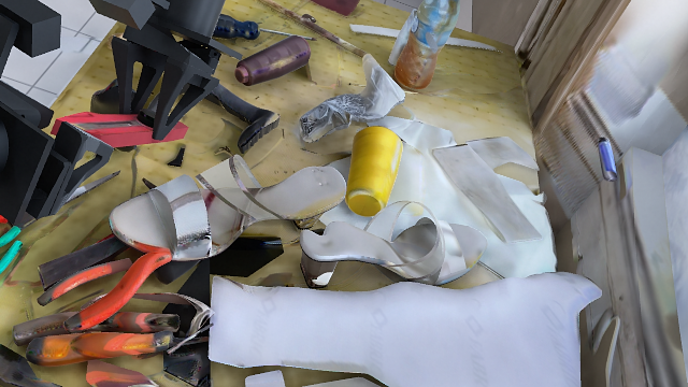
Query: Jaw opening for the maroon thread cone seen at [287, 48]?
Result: ~47 mm.
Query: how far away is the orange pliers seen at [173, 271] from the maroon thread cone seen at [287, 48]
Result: ~431 mm.
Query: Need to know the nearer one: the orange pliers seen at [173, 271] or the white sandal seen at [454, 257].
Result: The orange pliers.
